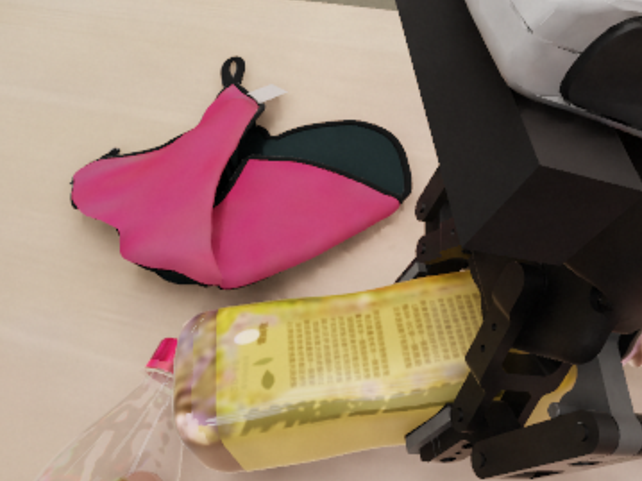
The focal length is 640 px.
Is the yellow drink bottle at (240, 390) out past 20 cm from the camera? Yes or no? yes
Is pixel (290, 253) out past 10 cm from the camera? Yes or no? yes
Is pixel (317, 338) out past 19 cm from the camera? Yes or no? yes
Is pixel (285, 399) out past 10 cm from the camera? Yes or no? yes
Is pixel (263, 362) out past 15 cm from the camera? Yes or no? yes
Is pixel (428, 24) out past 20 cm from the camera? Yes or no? no
